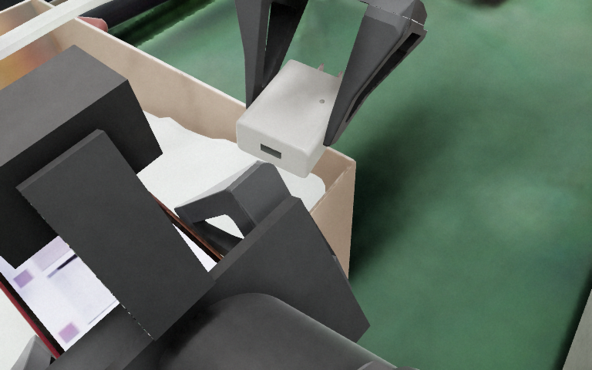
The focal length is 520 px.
Checking the white charger plug located at (277, 112) against point (93, 21), the one with less depth is the white charger plug located at (277, 112).
For the white cable located at (11, 40) versus point (507, 232), the deeper object is point (507, 232).
From the lens, point (313, 179) is about 14.3 inches away.
The picture puts point (148, 272) at a depth of 4.8 inches.
As the crow flies, the white cable located at (11, 40) to the white charger plug located at (277, 112) is 5.0 inches.
